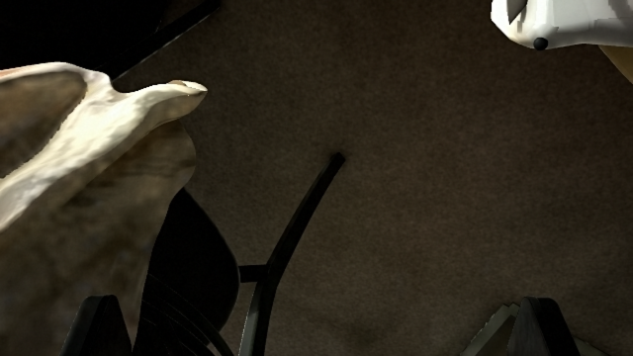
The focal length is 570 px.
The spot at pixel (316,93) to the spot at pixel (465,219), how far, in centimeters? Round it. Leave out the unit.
42
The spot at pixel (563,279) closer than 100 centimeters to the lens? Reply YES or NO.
NO
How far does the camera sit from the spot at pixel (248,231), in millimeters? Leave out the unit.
1344
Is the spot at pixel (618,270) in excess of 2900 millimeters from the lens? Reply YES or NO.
NO
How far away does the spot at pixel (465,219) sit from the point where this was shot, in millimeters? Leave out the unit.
1230
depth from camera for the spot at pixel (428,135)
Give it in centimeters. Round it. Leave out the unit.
116
